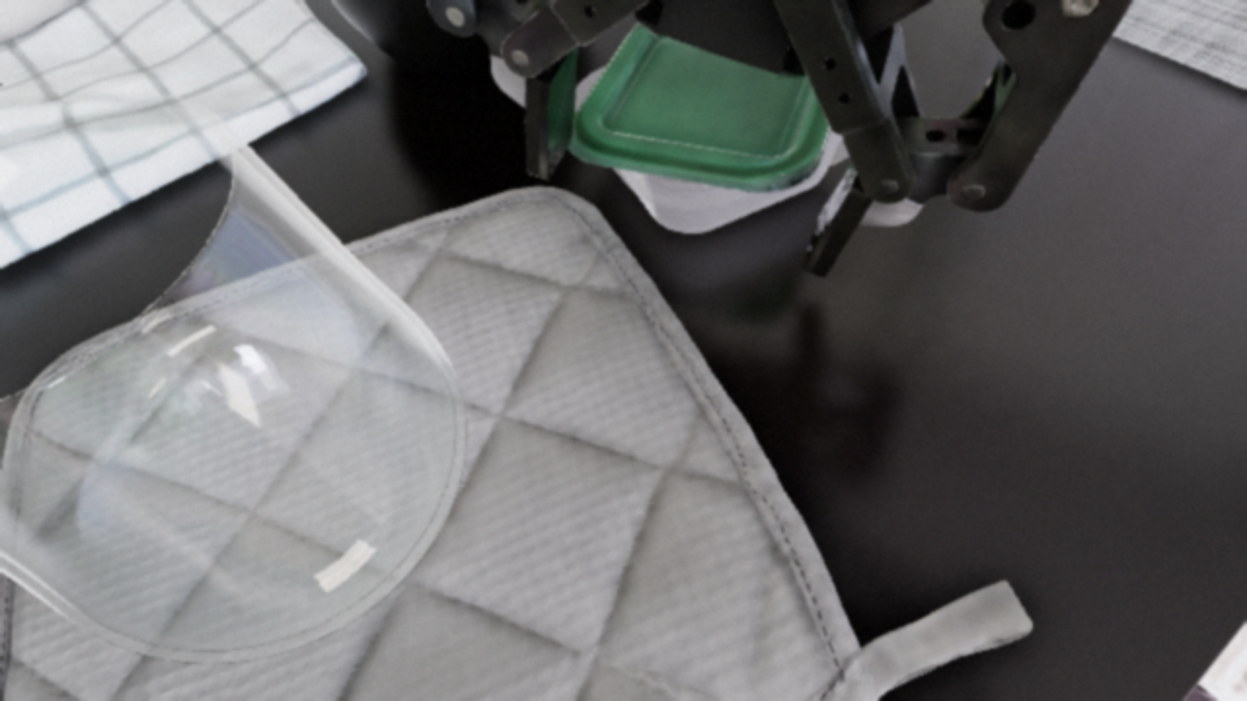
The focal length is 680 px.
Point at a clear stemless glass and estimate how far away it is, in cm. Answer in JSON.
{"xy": [156, 493], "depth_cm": 9.7}
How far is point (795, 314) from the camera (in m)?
0.224
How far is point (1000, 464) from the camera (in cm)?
18.8
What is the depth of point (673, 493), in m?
0.181
